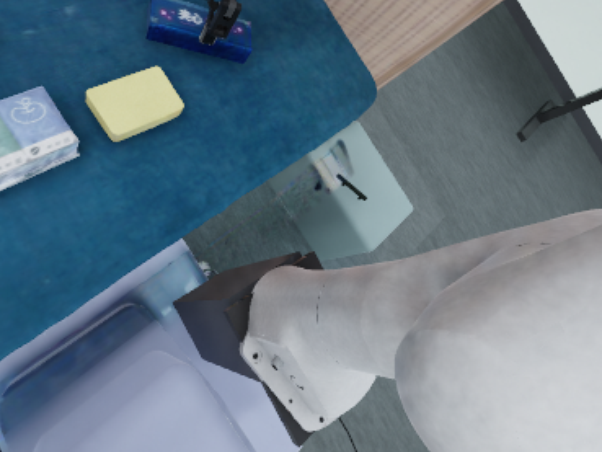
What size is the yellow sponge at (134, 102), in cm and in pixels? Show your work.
True size ≈ 11.2 cm
Endpoints: (96, 118), (172, 87)
Apparent size = sqrt((172 - 96)^2 + (118 - 87)^2) = 82 px
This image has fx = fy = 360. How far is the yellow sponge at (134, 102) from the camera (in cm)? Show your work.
Depth = focal length * true size / apparent size = 360 * 11.2 / 82 = 49.2 cm
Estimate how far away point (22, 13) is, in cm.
47.0
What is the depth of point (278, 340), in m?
0.422
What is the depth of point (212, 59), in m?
0.584
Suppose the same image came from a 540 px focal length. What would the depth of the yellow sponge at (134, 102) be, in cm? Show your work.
Depth = focal length * true size / apparent size = 540 * 11.2 / 82 = 73.8 cm
